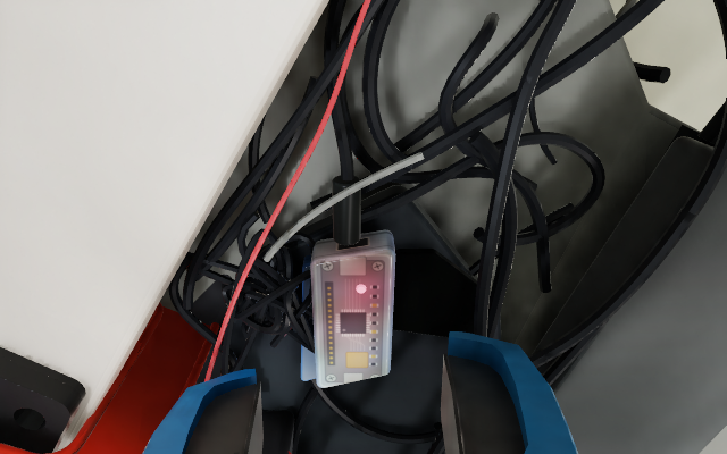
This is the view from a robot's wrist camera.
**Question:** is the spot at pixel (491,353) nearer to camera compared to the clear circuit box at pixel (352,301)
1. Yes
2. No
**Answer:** 1.

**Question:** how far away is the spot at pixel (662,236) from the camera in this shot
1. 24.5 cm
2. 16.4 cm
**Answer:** 2.

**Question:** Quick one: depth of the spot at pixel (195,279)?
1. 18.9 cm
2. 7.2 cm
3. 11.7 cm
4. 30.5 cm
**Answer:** 1.

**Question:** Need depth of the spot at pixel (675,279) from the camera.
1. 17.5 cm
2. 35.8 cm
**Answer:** 1.

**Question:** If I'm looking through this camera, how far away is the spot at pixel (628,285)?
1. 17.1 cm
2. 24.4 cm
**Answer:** 1.

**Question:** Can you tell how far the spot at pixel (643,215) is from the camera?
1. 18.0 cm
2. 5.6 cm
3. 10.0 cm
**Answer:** 1.

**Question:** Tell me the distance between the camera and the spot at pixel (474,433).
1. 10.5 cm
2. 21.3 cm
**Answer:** 1.

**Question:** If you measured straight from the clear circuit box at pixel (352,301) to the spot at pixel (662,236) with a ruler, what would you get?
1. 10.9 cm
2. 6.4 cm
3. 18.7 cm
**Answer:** 1.

